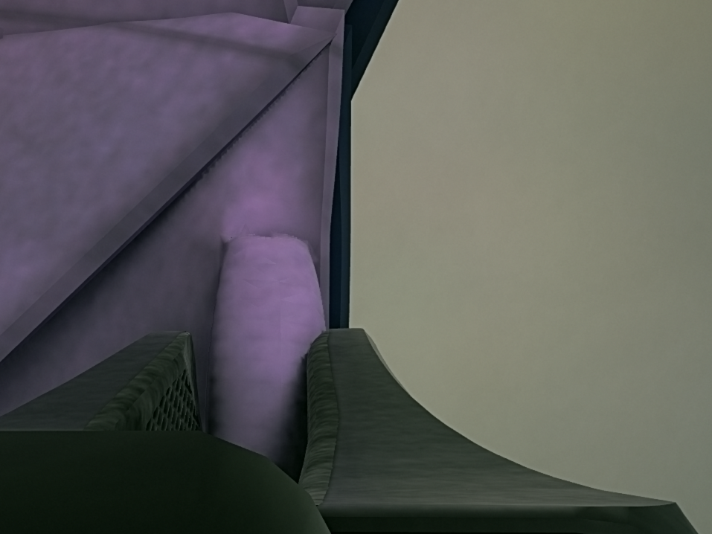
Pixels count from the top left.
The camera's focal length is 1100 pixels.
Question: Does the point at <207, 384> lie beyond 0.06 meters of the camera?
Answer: yes

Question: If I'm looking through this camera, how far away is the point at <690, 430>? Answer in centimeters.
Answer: 38.7 centimeters

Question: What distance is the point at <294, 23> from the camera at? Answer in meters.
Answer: 0.146 meters

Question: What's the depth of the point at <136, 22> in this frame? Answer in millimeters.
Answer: 152 millimeters

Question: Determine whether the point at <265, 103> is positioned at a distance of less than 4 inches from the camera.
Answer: no

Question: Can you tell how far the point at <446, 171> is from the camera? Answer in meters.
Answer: 0.312 meters

